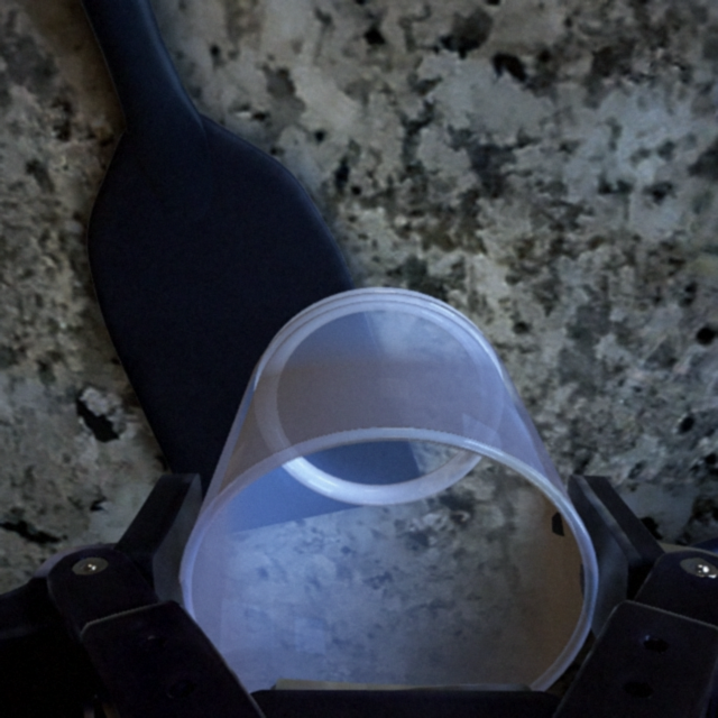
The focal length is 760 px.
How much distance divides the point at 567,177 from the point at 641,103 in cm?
3.2

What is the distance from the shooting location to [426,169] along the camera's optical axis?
0.260 meters

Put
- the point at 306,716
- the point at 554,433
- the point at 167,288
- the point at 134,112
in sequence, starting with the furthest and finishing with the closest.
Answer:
the point at 554,433 > the point at 167,288 > the point at 134,112 > the point at 306,716

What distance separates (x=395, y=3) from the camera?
23.7 cm

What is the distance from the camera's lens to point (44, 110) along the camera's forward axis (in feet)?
0.833

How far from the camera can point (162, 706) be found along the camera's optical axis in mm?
73

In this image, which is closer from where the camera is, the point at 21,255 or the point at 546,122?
the point at 546,122

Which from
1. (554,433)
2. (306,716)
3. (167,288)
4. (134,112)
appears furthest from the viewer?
(554,433)

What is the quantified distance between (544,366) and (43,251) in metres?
0.191

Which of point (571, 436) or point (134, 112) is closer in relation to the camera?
point (134, 112)

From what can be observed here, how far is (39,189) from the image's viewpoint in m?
0.266

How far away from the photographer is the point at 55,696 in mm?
105

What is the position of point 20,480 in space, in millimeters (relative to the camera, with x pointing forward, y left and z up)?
(320, 143, -51)

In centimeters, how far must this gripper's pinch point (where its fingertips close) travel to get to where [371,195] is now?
13.3

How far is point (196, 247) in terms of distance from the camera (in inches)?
10.53

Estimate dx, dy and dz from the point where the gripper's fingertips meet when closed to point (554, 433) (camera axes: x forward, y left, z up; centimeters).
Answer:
(14.1, -7.4, 0.1)

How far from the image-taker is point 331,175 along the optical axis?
261mm

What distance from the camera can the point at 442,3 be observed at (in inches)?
9.33

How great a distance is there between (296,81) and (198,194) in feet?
0.164

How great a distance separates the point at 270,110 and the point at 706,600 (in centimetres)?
20.5

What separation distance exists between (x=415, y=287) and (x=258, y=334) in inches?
2.39

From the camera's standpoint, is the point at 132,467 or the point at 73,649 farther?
the point at 132,467

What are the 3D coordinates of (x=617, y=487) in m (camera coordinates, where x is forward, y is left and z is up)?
(0.315, -0.107, -0.053)

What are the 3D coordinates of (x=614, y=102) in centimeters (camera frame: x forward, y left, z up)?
(24.9, -8.4, 8.4)

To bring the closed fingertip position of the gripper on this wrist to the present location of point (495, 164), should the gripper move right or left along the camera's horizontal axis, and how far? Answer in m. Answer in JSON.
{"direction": "right", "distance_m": 0.041}

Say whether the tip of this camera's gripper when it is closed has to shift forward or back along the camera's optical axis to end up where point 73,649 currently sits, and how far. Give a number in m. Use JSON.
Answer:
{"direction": "back", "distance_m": 0.070}

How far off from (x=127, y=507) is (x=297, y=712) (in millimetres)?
261
